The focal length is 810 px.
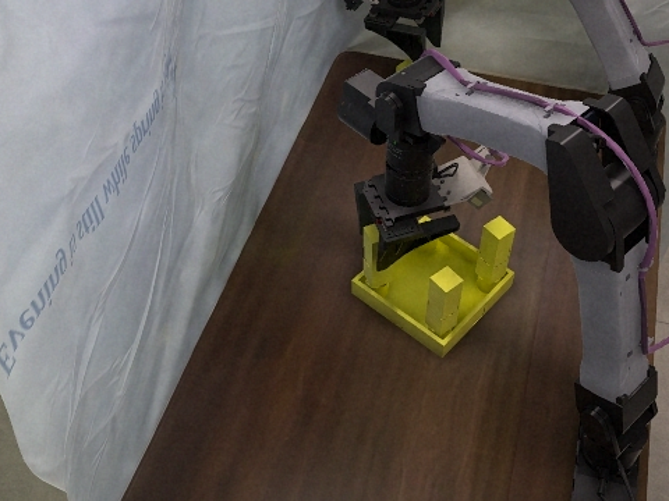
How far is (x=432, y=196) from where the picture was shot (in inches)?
38.83

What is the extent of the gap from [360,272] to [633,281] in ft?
1.555

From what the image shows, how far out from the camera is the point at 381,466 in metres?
0.976

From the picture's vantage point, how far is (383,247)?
0.975m

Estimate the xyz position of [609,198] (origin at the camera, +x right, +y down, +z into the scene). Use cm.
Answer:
(24.2, -4.6, 69.8)

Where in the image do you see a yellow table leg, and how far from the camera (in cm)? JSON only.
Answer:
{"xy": [445, 297], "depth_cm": 98.7}

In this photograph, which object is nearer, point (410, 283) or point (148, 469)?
point (148, 469)

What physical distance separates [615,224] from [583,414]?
0.268m

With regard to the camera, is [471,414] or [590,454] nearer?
[590,454]

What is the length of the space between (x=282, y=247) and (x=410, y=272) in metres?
0.195

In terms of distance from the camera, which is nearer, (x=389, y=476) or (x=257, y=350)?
(x=389, y=476)

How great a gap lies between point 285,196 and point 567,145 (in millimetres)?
649

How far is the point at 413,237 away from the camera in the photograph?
97.3 centimetres

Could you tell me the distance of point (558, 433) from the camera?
3.268 feet

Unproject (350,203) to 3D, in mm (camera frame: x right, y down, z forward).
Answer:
(25, -73, 1252)

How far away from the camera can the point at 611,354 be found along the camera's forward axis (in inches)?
32.08

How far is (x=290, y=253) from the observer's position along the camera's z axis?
119.1 centimetres

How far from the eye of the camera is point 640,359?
0.835 m
